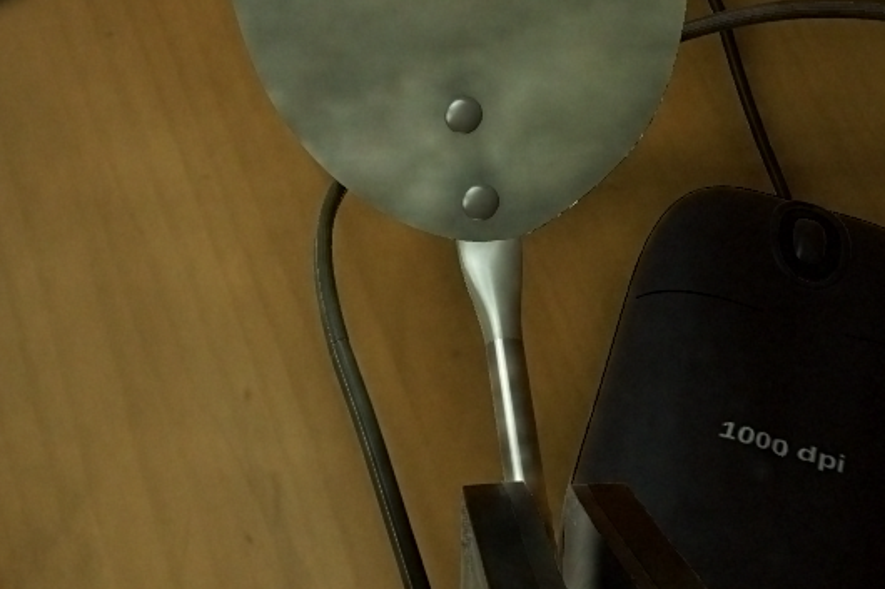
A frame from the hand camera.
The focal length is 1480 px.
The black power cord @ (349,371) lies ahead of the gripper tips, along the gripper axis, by 2.6 inches.
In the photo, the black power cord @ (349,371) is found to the left of the gripper.
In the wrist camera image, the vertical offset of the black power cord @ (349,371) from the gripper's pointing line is 0.1 inches up.
